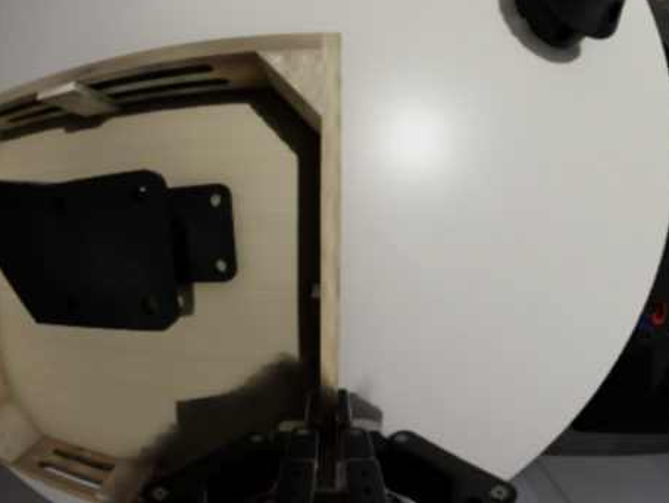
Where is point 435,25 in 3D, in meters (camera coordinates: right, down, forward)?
(0.064, -0.139, 0.184)

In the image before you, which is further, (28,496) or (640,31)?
(28,496)

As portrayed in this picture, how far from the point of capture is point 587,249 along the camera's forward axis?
20.3cm

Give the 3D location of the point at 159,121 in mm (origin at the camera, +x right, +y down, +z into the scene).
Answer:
(-105, -78, 187)

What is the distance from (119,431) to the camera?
21.3 cm

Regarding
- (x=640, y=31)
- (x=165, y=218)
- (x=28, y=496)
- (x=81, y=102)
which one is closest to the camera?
(x=165, y=218)

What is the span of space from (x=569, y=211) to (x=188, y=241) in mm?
239

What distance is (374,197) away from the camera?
0.645 feet

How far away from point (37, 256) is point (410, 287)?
0.622 feet

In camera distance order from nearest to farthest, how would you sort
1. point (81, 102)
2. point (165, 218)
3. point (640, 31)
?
point (165, 218)
point (81, 102)
point (640, 31)

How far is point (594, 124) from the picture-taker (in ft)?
0.630

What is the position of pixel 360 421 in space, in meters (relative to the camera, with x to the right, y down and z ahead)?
(0.012, 0.078, 0.151)

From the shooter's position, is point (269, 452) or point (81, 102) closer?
point (269, 452)

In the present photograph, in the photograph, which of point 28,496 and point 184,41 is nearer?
point 184,41

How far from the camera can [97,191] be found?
0.104m

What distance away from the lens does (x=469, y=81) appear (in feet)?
0.619

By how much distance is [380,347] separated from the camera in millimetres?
208

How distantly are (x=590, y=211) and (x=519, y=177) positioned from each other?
0.210ft

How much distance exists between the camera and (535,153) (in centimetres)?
19.4

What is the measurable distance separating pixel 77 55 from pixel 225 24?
0.384 feet

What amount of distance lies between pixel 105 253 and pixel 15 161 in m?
0.192

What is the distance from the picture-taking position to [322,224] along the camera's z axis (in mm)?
146

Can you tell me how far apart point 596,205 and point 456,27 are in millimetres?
152
